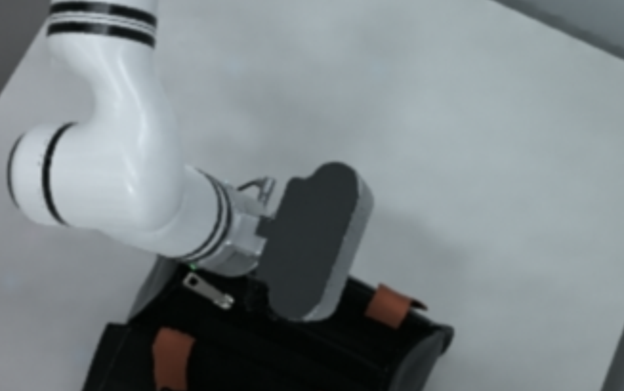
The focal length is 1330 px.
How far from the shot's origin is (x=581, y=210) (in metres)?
1.234

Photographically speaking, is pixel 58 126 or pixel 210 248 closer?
pixel 58 126

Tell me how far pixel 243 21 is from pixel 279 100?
0.286ft

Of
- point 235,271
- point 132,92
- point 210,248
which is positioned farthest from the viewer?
point 235,271

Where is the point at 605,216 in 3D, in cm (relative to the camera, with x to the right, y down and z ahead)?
(27.2, 1.9, 123.5)

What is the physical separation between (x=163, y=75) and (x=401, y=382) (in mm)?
389

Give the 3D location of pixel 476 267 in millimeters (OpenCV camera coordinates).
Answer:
(148, 65, 1202)

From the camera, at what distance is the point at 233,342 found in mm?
998

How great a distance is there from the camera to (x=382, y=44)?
127.3 cm

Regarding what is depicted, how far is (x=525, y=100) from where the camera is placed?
1269mm

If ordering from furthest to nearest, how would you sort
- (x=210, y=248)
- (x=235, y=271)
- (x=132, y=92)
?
(x=235, y=271) > (x=210, y=248) > (x=132, y=92)

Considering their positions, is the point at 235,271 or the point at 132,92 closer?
the point at 132,92

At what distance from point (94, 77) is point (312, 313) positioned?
7.77 inches

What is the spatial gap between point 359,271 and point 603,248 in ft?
0.752

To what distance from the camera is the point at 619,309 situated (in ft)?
3.945

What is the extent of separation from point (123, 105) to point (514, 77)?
65.1 centimetres

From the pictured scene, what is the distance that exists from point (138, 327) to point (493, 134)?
1.425ft

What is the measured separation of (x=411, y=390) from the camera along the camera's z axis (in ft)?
3.496

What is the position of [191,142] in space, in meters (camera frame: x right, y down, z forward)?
(-0.109, -0.049, 1.214)

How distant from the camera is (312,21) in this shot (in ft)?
4.179

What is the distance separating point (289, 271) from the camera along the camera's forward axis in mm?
803

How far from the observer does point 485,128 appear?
125.4 centimetres
